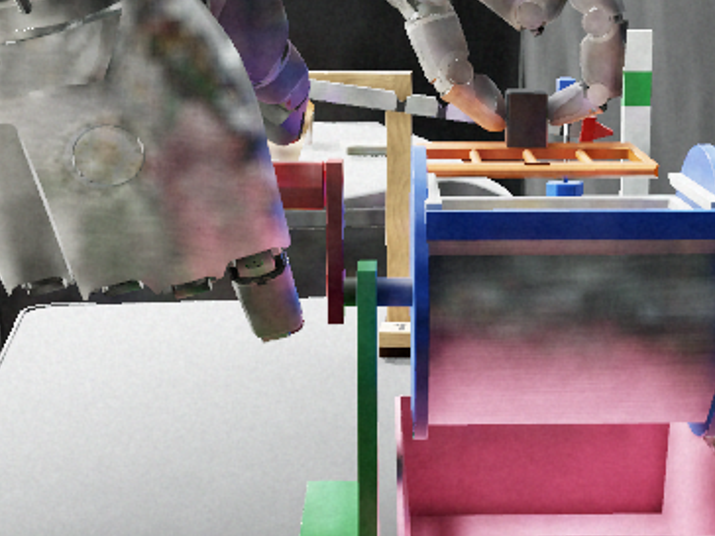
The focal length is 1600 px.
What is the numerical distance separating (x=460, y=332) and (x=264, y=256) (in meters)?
0.092

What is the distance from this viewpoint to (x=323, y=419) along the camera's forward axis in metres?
0.875

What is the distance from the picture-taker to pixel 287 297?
503mm

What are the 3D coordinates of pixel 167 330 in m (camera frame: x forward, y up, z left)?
(1.105, -0.043, 0.130)

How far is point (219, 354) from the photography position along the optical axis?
103.3 centimetres

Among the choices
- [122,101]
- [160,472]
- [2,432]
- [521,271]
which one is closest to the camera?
[122,101]

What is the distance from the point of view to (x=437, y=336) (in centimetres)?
54.2

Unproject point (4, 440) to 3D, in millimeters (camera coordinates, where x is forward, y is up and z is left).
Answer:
(840, -90, 183)

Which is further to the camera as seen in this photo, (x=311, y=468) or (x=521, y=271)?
(x=311, y=468)

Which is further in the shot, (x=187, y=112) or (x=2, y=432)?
(x=2, y=432)

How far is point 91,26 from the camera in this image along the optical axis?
1.359ft

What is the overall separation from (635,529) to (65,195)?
0.328 meters

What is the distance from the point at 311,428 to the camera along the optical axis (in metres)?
0.855

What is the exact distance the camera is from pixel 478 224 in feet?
1.756

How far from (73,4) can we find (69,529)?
1.136 feet

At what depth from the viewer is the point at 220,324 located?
112.3cm

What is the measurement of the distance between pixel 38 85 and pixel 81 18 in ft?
0.070

